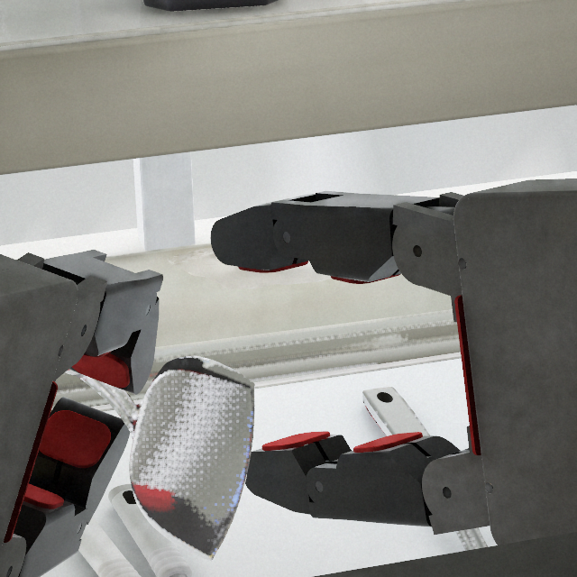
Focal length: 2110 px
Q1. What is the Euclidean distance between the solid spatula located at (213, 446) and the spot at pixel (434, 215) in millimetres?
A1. ~153 mm

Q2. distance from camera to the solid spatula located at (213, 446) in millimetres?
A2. ~999 mm

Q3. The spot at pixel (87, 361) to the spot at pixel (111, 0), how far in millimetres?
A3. ~289 mm

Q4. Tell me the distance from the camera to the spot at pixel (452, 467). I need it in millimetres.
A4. ~1032 mm

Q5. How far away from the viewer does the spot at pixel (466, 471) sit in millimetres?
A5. ~1025 mm

